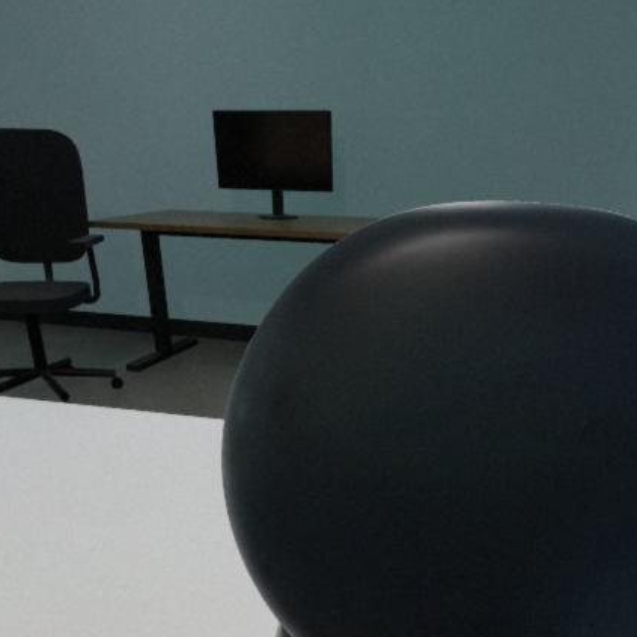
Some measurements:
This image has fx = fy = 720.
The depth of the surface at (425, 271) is 13.1 cm.
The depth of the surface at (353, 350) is 13.3 cm.
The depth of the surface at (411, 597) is 12.7 cm.
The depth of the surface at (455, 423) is 12.4 cm.
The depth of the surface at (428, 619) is 12.7 cm.
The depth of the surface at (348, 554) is 13.2 cm.
